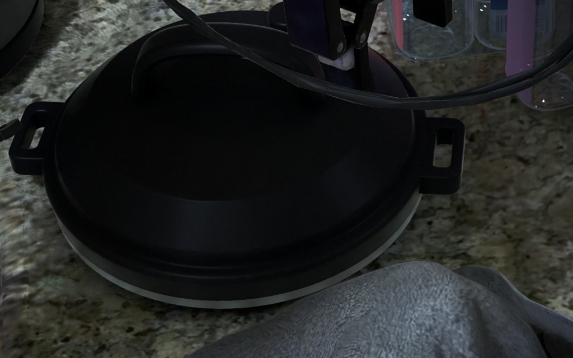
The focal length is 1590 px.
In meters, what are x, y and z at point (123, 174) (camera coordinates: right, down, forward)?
(-0.109, -0.003, 1.063)

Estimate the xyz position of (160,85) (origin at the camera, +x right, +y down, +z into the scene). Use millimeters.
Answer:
(-88, -65, 1112)

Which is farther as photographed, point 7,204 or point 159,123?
point 7,204

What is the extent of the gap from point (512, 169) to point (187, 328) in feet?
0.88

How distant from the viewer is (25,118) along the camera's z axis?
1.17 metres

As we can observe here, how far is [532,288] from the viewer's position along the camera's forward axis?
106.8cm

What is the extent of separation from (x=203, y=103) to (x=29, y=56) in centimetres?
25.4

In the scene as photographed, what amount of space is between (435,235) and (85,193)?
24.4 centimetres

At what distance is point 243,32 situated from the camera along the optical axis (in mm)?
1071

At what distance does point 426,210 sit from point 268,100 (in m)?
0.14

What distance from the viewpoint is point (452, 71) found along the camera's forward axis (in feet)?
4.06

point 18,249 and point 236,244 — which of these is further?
point 18,249

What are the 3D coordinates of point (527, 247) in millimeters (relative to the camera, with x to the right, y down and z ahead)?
(166, 47, 1096)

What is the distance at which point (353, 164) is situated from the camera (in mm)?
1063

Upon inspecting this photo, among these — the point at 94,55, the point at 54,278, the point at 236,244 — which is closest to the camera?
the point at 236,244

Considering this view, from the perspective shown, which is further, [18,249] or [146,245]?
[18,249]

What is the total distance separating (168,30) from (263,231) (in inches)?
6.24

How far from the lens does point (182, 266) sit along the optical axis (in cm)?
104.5

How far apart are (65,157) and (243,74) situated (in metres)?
0.14

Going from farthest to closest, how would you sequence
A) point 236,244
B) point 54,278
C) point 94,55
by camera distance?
1. point 94,55
2. point 54,278
3. point 236,244

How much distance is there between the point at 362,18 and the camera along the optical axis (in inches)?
31.15

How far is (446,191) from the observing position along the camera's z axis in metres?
1.10

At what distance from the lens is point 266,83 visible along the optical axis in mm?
1105
